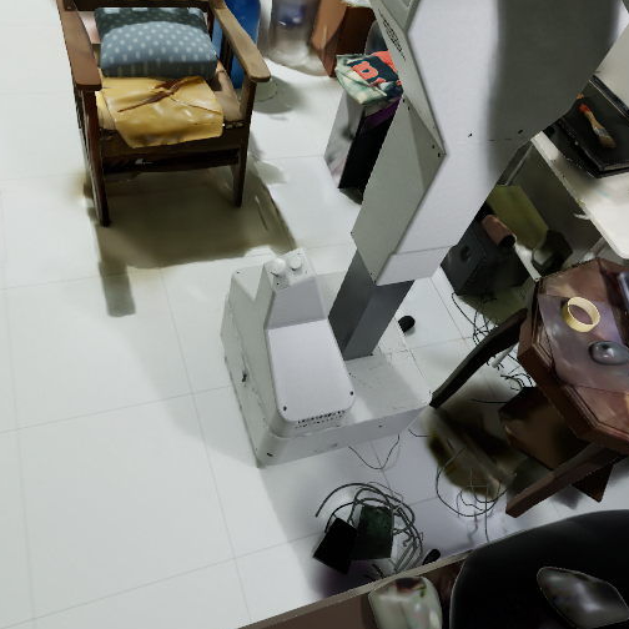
Q: Which one's nearer, the blue patterned cushion near x=126, y=38 or the surface at x=548, y=580?
A: surface at x=548, y=580
Q: Estimate the distance that separates the blue patterned cushion near x=126, y=38 and the wooden chair near x=91, y=109. Use meters. Leave out the unit.
A: 0.34
Q: When you look at this picture and think about how far things are from the camera, which would you say is nearer, the surface at x=483, y=167 or the wooden chair near x=91, y=109?
A: surface at x=483, y=167
